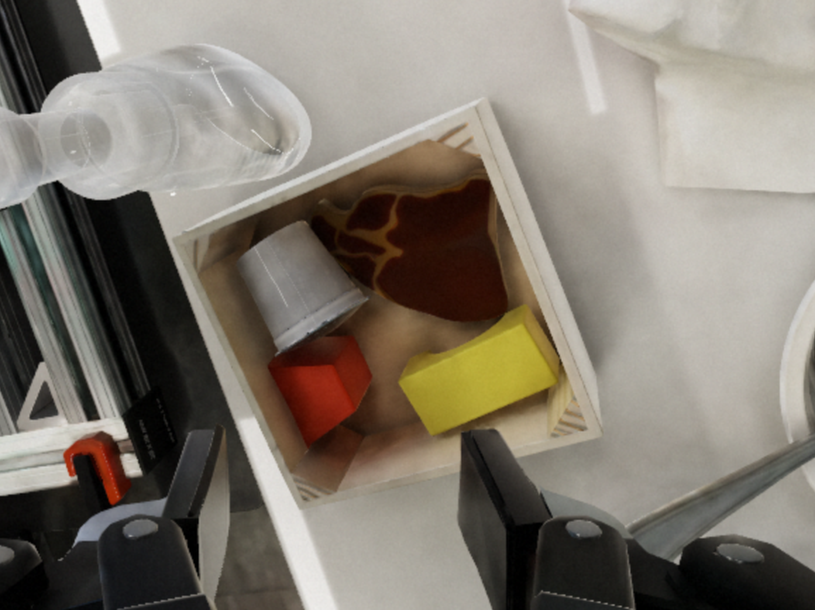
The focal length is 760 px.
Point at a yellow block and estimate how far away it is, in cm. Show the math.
Location: (485, 375)
Endpoints: (411, 405), (548, 340)
Apparent size = √((548 - 411)² + (405 - 340)²) = 152 px
True size ≈ 6.5 cm
Distance = focal length · true size / apparent size = 760 · 6.5 / 152 = 32.5 cm
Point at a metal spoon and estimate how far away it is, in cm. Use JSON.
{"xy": [664, 526], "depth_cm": 26.4}
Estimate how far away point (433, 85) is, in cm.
32.7
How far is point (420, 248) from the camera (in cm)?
33.5
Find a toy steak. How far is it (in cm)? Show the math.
Location: (387, 234)
Endpoints: (344, 267), (497, 242)
Apparent size = √((497 - 344)² + (267 - 242)²) = 155 px
True size ≈ 6.9 cm
Distance = focal length · true size / apparent size = 760 · 6.9 / 155 = 33.8 cm
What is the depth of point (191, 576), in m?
0.10
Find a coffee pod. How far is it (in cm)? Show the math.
Location: (295, 254)
Endpoints: (265, 239), (327, 333)
Apparent size = √((327 - 265)² + (333 - 239)²) = 113 px
True size ≈ 4.8 cm
Distance = focal length · true size / apparent size = 760 · 4.8 / 113 = 32.3 cm
